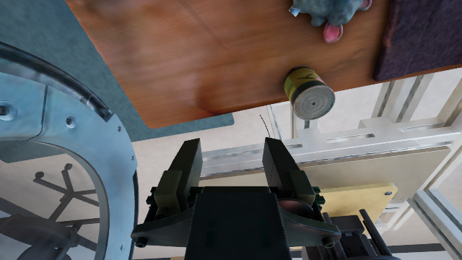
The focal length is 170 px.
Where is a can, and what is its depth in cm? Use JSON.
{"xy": [303, 87], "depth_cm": 18.1}
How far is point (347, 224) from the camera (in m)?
0.25
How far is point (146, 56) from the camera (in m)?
0.21
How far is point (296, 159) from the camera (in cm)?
26.1
